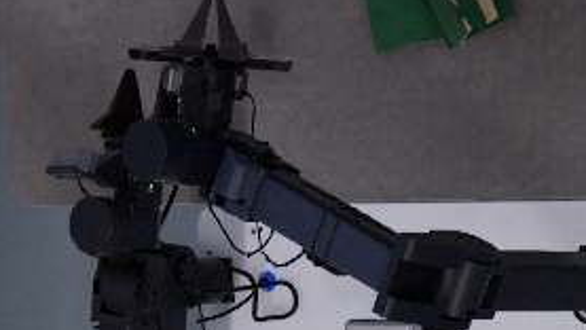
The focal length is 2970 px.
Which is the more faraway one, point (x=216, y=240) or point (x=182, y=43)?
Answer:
Point (x=216, y=240)
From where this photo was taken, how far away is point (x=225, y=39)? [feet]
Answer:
10.0 ft
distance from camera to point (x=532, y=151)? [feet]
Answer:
10.9 ft
